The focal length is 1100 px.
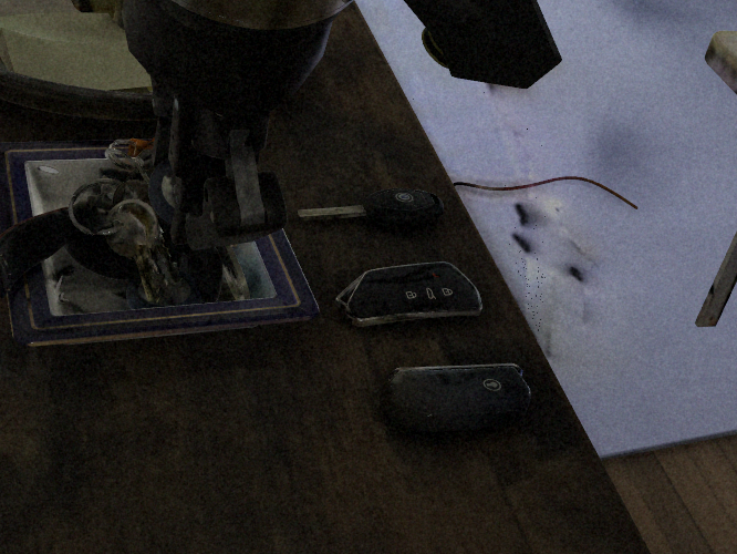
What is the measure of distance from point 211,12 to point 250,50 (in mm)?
27

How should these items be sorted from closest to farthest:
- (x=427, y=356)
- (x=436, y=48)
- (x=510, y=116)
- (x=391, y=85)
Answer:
(x=436, y=48) < (x=427, y=356) < (x=391, y=85) < (x=510, y=116)

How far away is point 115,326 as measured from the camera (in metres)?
0.50

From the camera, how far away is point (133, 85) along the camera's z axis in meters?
0.69

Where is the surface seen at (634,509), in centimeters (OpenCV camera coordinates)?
(37.1, 32.3, 153.9)

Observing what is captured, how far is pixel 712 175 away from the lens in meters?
2.31

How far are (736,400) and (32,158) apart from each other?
4.619ft

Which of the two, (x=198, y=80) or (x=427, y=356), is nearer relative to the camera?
(x=198, y=80)

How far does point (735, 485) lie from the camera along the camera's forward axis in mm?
1609

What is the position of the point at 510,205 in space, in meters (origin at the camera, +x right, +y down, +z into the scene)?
(0.271, -0.136, 2.088)

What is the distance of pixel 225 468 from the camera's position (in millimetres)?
480

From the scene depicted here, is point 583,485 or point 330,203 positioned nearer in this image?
point 583,485

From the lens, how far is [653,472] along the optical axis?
160.2 centimetres

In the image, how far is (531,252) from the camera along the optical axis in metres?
1.98

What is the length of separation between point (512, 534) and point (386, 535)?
5.6 centimetres

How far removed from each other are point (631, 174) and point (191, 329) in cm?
187.3

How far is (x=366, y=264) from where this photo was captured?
61.3 centimetres
